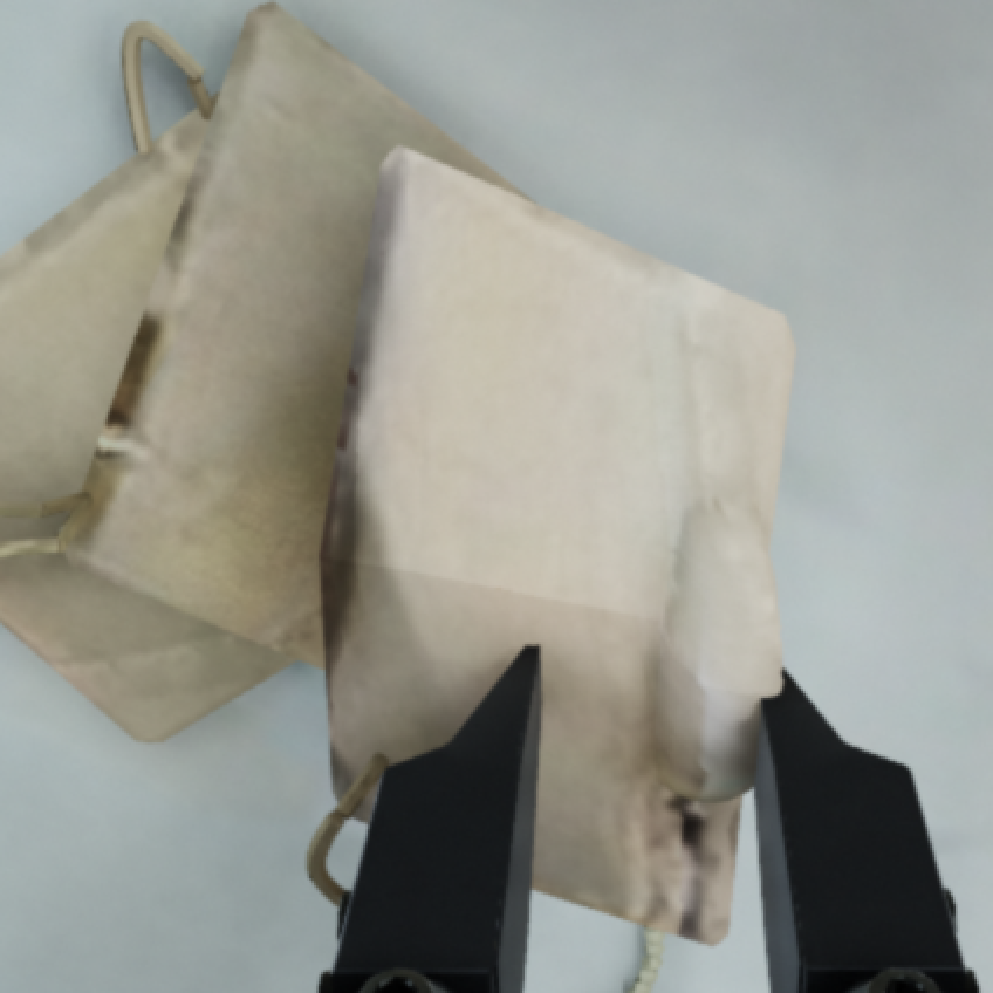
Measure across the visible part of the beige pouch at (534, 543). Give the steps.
True size ~ 5.2 cm
Edges: (324, 522), (772, 567)
Size in the image = sqrt((772 - 324)**2 + (567 - 522)**2) = 450 px
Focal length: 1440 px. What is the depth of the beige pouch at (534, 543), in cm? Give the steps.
Depth = focal length * true size / size in the image = 1440 * 5.2 / 450 = 16.6 cm
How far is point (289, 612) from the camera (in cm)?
23.3
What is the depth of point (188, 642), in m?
0.239
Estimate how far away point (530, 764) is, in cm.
14.5
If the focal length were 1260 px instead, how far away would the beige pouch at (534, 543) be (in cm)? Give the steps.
Depth = focal length * true size / size in the image = 1260 * 5.2 / 450 = 14.6 cm
